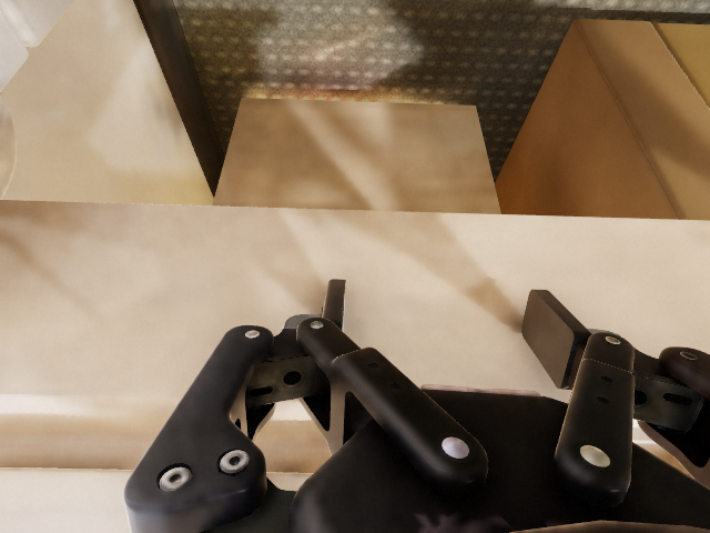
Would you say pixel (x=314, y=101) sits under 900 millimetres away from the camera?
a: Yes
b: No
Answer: a: Yes
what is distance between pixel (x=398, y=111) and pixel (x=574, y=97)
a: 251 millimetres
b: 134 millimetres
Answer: a: 251 millimetres
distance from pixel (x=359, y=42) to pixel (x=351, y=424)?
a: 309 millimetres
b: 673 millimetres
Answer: b: 673 millimetres
